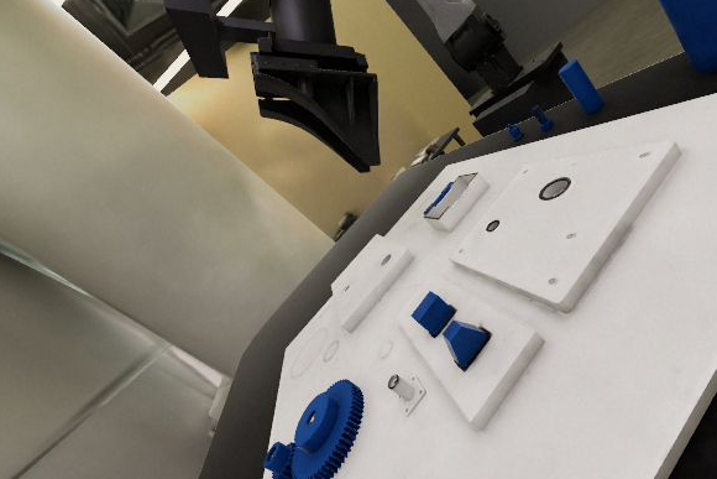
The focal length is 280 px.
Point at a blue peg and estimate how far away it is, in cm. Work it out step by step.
Pixel: (591, 104)
Endpoints: (566, 64), (597, 111)
Apparent size = sqrt((597 - 566)**2 + (111 - 64)**2) = 56 px
Real size ~ 5.1 cm
Depth = focal length * real size / apparent size = 280 * 5.1 / 56 = 25.5 cm
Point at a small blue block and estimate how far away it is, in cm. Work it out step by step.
Pixel: (460, 342)
Endpoints: (446, 329), (476, 352)
Apparent size = sqrt((476 - 446)**2 + (352 - 329)**2) = 38 px
Real size ~ 1.9 cm
Depth = focal length * real size / apparent size = 280 * 1.9 / 38 = 14.0 cm
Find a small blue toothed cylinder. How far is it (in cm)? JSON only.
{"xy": [281, 454], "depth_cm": 19.3}
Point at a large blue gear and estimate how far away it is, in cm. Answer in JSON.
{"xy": [315, 458], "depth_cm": 17.4}
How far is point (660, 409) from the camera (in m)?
0.087
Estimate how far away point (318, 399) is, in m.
0.201
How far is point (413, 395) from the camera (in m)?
0.163
